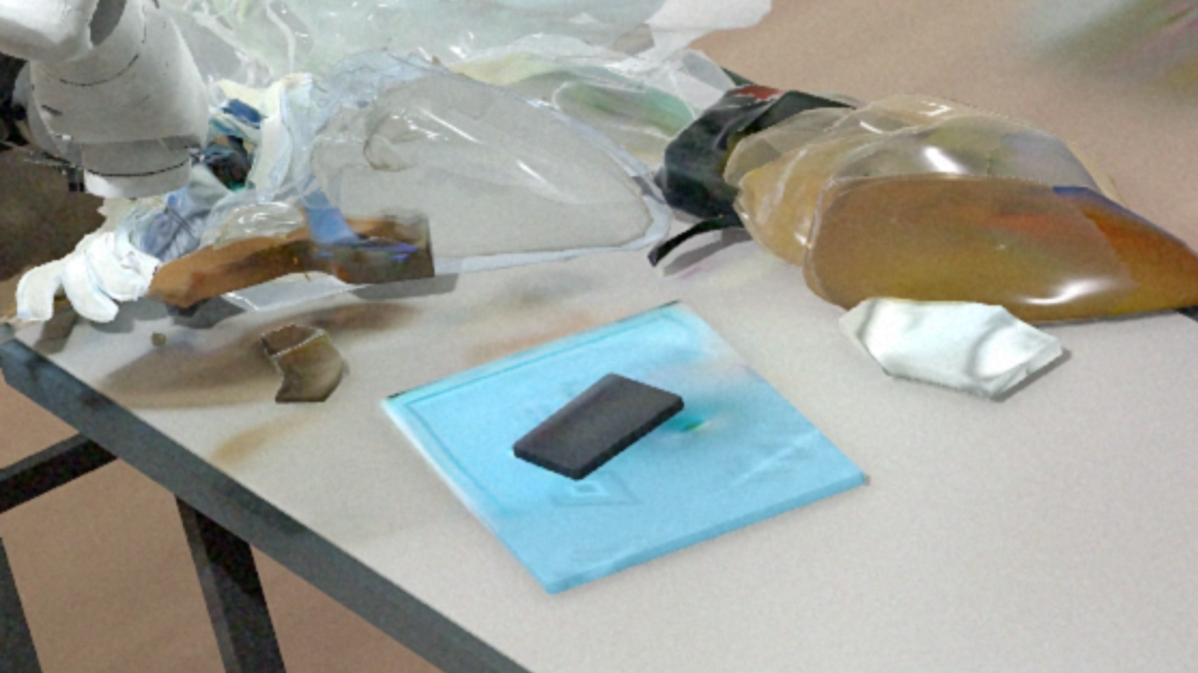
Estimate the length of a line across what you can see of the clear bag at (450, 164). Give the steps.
Actual span: about 28.1 cm
Endpoints: (284, 146), (657, 187)
Span in pixels = sqrt((657 - 284)^2 + (187 - 146)^2) = 375 px
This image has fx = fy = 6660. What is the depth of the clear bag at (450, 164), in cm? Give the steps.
Distance from the camera = focal length * actual span / span in pixels = 6660 * 28.1 / 375 = 499.1 cm
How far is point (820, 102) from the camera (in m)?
4.73
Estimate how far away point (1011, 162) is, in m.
4.63
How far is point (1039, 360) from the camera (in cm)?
445.3
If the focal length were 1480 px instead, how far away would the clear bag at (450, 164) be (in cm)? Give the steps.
Distance from the camera = focal length * actual span / span in pixels = 1480 * 28.1 / 375 = 110.9 cm
